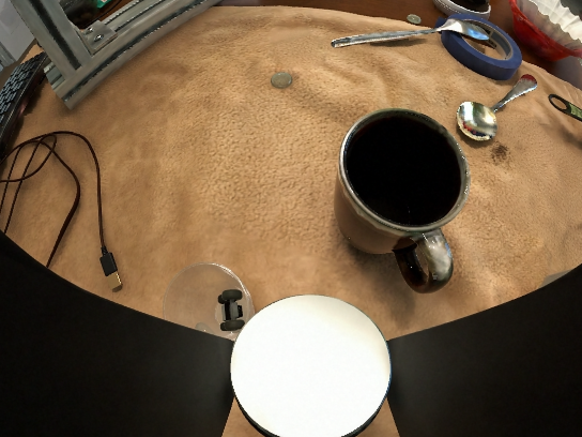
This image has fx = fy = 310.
Depth to the dark brown mug at 398,174, please. 214 mm.
Depth to the red bowl at 519,21, please. 290 mm.
Depth to the usb cable at 110,267, please. 223 mm.
Depth to the jar lid at 339,353, please. 71 mm.
Depth to the white coffee filters at 564,28, please. 281 mm.
Depth to the point at 346,13, please. 319 mm.
